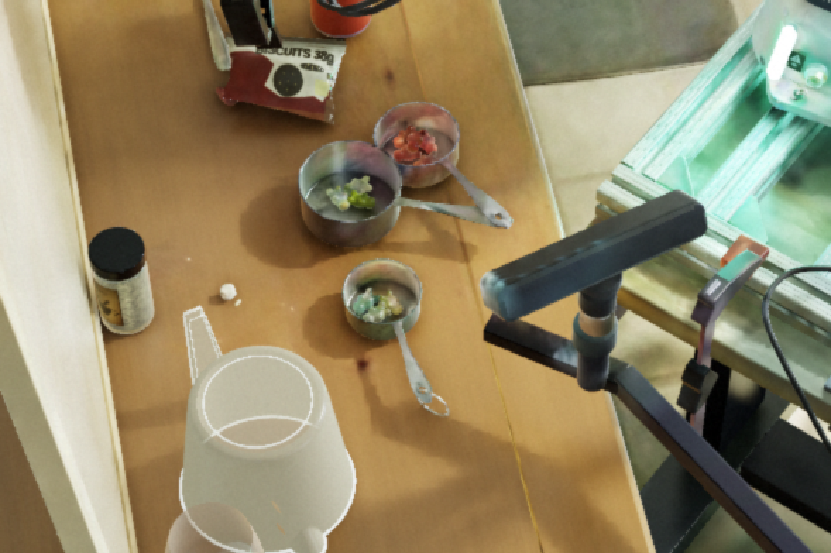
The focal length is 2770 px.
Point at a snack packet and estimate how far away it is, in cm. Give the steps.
Location: (295, 76)
Edges: (230, 64), (334, 81)
Size in pixels = √((334 - 230)² + (81 - 64)²) = 105 px
Physical size ≈ 8.9 cm
Depth = focal length · physical size / size in pixels = 2770 · 8.9 / 105 = 234.8 cm
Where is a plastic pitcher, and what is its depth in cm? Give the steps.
Location: (256, 456)
Edges: (184, 432), (341, 436)
Size in pixels = √((341 - 184)² + (436 - 432)²) = 157 px
Physical size ≈ 11.8 cm
Depth = focal length · physical size / size in pixels = 2770 · 11.8 / 157 = 208.2 cm
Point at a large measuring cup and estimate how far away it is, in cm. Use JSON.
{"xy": [366, 227], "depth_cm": 226.3}
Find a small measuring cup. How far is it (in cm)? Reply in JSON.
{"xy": [383, 268], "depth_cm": 225.3}
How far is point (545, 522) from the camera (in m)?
2.143
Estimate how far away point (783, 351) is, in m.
2.362
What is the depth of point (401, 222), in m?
2.302
